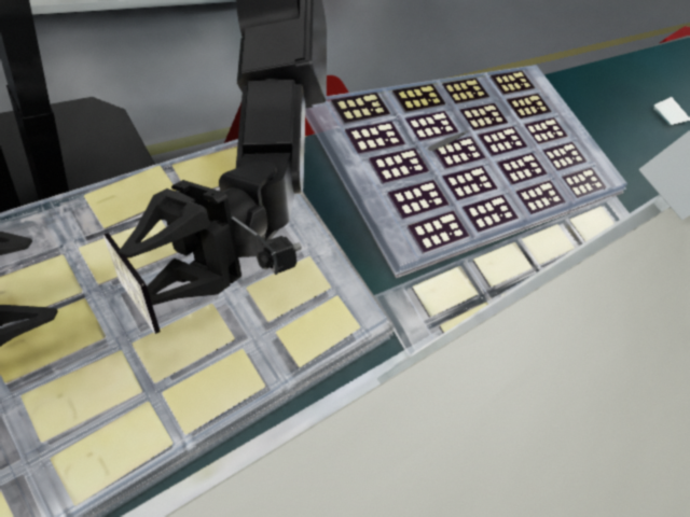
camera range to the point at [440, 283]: 32.1 inches
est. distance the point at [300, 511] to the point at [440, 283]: 26.2 inches
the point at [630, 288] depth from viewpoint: 10.7 inches
